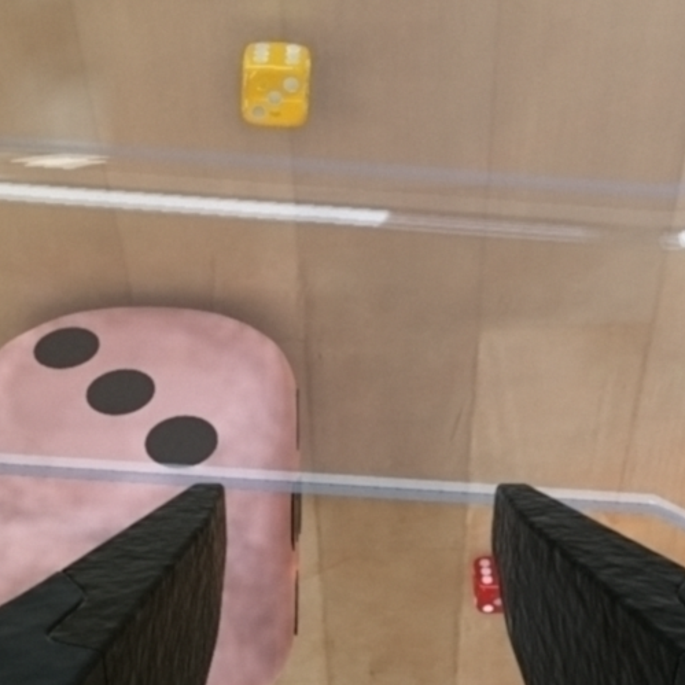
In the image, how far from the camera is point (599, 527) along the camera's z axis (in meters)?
0.112

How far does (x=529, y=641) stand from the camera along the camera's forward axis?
0.382 feet

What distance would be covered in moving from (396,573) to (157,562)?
0.817ft

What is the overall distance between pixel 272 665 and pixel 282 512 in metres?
0.041

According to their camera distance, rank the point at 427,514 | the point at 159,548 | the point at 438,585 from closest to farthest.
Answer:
the point at 159,548 → the point at 427,514 → the point at 438,585

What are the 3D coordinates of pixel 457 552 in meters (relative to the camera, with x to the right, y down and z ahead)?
(0.038, 0.070, 0.332)

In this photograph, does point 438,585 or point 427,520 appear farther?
point 438,585

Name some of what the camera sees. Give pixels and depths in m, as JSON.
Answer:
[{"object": "tiny yellow die", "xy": [272, 85], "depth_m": 0.204}]

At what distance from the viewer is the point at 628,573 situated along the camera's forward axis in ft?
0.320

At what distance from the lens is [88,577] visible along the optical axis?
95 millimetres

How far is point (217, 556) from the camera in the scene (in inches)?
4.78

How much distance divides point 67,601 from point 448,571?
10.36 inches

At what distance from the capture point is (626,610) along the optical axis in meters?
0.089

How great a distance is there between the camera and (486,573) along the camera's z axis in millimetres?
326

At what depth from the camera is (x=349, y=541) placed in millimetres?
329

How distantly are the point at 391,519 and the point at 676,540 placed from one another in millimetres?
94

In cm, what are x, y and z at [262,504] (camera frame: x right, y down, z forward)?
(-1.7, 3.5, 21.7)

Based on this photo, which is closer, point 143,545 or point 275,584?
point 143,545
